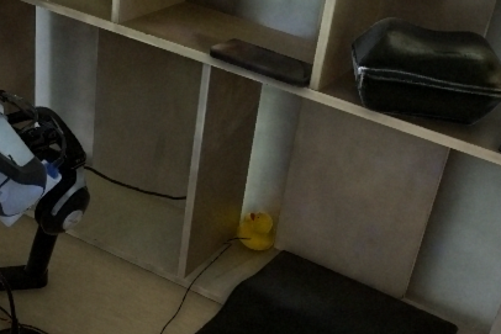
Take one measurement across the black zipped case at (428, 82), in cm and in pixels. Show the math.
Physical size ≈ 14.3 cm
Edge pixels: (422, 119), (437, 31)
Size in pixels = √((437 − 422)² + (119 − 31)²) = 89 px
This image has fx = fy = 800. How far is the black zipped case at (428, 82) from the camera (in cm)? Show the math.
Distance from the camera = focal length × physical size ÷ size in pixels = 800 × 14.3 ÷ 89 = 128.5 cm
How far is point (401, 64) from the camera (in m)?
1.193
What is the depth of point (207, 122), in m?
1.447
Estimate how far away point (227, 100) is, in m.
1.487
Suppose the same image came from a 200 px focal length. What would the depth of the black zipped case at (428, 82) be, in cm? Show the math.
Distance from the camera = focal length × physical size ÷ size in pixels = 200 × 14.3 ÷ 89 = 32.1 cm
